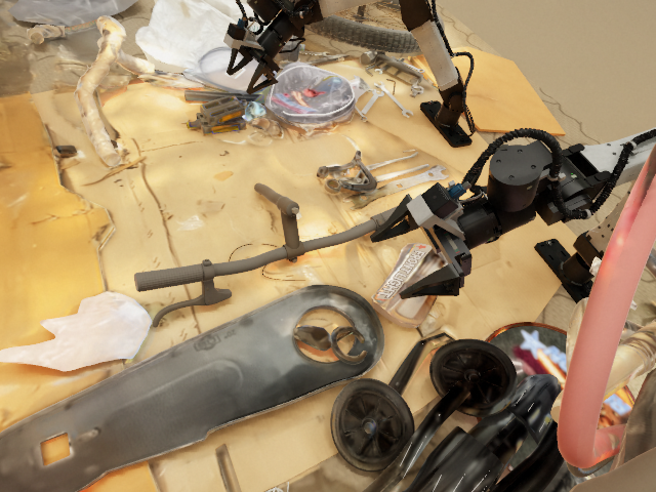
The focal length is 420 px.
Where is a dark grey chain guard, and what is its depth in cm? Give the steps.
Pixel: (264, 352)
Opposite edges: (167, 348), (204, 440)
Apparent size = √((204 − 167)² + (440 − 348)²) = 99 px
Actual size ≈ 16.0 cm
Depth = focal length × actual size ÷ apparent size = 420 × 16.0 ÷ 99 = 67.9 cm
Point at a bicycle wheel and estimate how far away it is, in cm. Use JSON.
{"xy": [373, 42], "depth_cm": 129.2}
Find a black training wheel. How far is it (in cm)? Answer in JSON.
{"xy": [384, 425], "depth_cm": 65.2}
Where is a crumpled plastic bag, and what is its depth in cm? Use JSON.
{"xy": [82, 337], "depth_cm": 66.7}
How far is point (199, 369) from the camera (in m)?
0.691
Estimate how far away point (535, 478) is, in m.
0.631
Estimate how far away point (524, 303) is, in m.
0.893
